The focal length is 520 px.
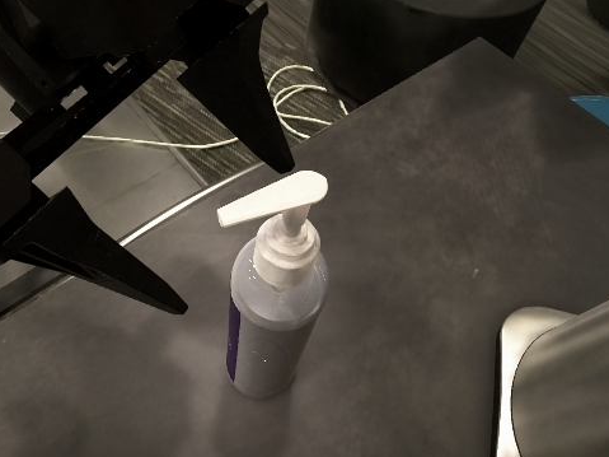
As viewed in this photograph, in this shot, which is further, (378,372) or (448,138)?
(448,138)

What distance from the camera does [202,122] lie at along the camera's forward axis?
5.240ft

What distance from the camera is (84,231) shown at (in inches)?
7.06

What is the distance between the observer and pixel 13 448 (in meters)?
0.316

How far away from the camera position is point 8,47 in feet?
0.533

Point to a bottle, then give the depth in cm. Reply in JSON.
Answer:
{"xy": [285, 331], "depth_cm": 24.3}

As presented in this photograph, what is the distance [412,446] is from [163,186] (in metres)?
1.227

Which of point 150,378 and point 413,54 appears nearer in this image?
point 150,378

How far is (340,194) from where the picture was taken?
0.452 metres

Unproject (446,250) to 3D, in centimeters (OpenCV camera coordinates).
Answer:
(11.8, 1.7, 43.7)

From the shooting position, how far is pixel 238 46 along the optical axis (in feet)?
0.733

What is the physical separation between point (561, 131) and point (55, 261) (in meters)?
0.501

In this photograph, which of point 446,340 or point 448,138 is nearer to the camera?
point 446,340

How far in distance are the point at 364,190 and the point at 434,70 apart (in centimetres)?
18.8

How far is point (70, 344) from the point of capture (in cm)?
35.2

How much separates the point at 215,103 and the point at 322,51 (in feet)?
4.932

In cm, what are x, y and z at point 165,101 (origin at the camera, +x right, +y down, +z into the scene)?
(-44.4, -40.8, 162.2)

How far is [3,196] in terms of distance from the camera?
151 mm
